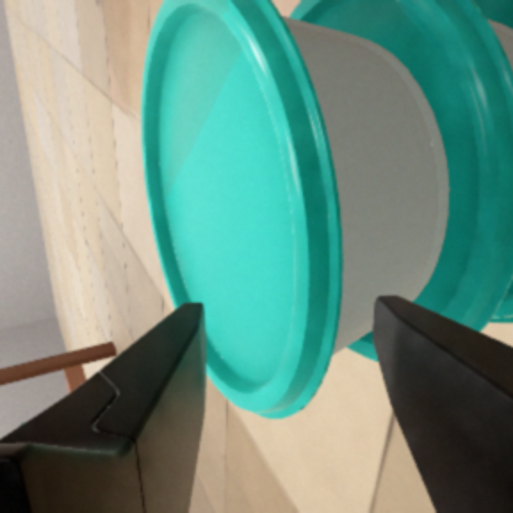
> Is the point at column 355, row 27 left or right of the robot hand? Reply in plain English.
Compared with the jaws, the point at column 355, row 27 is off to the right.
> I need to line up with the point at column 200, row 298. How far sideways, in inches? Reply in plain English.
Lining my fingers up with the point at column 200, row 298 takes a sideways move of 0.9 inches left.
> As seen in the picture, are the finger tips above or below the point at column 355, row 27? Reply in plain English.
The finger tips appear below the point at column 355, row 27 in the picture.
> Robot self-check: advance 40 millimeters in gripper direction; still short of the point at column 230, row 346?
Yes
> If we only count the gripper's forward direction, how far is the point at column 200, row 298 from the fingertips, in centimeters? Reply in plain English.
Only counting the approach direction, the point at column 200, row 298 is forward of the fingertip plane by 9.8 centimeters.
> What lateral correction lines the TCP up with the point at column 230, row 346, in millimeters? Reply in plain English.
I need to move sideways to line up with the point at column 230, row 346, and the move is 11 millimeters left.
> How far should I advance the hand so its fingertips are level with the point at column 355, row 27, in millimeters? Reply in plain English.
The remaining forward travel before the fingers are even with the point at column 355, row 27 is 104 millimeters.
